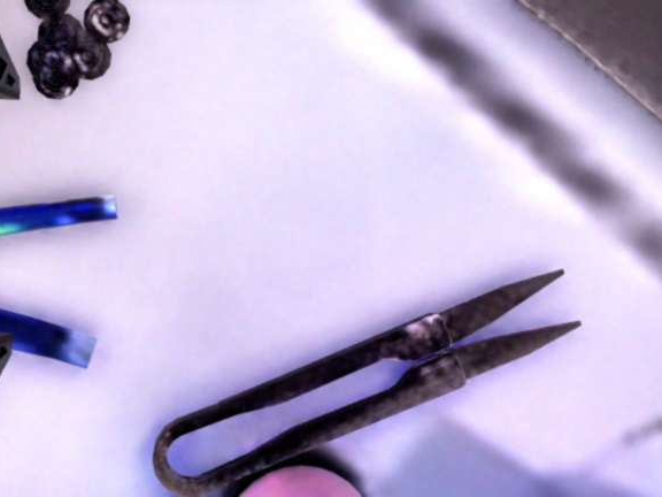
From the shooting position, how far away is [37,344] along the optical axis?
0.743ft

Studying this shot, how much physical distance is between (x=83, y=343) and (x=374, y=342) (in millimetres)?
67

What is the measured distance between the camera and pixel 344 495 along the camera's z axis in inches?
8.49

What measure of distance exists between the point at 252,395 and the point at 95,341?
1.49 inches

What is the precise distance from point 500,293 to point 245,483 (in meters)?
0.076

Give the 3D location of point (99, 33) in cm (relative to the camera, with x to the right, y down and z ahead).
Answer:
(-5.4, -5.0, 23.4)

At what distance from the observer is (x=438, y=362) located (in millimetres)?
239

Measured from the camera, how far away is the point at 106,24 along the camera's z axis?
9.15 inches

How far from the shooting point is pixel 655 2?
0.251m

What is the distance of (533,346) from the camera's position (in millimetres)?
247

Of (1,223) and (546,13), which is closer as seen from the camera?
(1,223)

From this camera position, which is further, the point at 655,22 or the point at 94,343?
the point at 655,22

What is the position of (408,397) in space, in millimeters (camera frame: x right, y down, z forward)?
(18, 35, 238)

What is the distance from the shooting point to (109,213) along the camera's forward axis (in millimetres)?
229

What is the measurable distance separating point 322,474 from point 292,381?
0.072ft

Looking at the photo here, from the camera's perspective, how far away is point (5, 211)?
22.6cm
